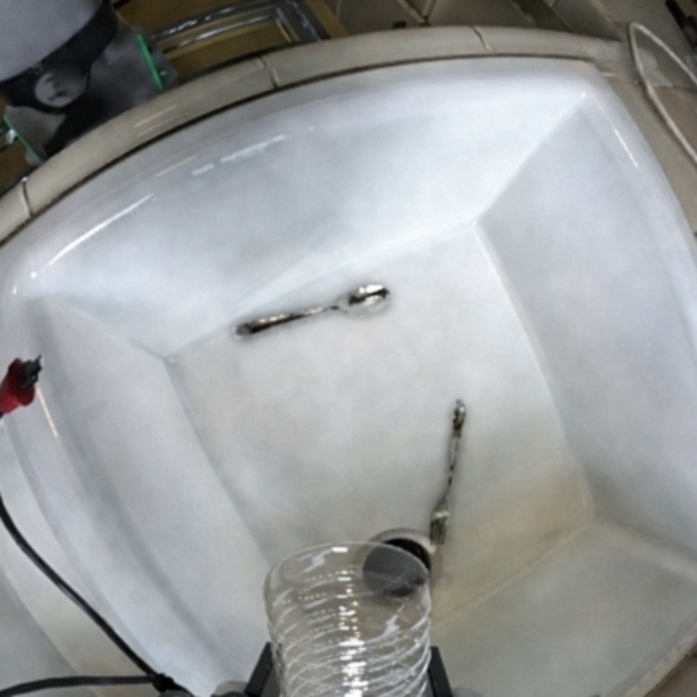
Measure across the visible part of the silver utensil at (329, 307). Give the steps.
Actual size ≈ 17.3 cm
Endpoints: (234, 326), (391, 295)
Size in the image = √((391 - 234)² + (326 - 295)²) = 160 px
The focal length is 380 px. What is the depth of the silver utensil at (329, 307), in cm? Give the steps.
Depth = focal length × actual size / size in the image = 380 × 17.3 / 160 = 41.1 cm
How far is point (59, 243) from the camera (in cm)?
14.0
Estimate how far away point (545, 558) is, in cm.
45.9
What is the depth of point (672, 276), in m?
0.225
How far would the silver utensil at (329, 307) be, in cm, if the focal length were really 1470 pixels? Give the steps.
Depth = focal length × actual size / size in the image = 1470 × 17.3 / 160 = 158.9 cm
